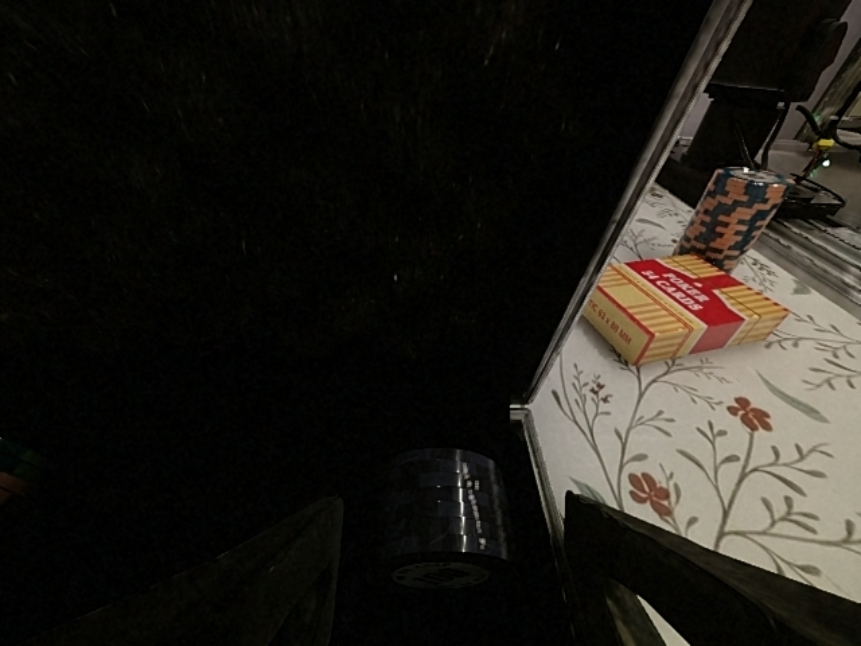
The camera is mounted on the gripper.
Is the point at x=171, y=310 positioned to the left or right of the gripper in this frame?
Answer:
Left.
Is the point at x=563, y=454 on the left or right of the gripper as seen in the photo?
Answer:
Right.
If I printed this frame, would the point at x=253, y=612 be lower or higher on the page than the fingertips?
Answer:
Lower.
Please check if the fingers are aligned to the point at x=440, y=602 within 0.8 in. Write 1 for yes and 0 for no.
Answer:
0
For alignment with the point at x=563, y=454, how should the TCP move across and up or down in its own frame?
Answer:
Right 1.9 in, then down 0.5 in.
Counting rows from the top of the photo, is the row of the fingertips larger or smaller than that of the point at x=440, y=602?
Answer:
Smaller.
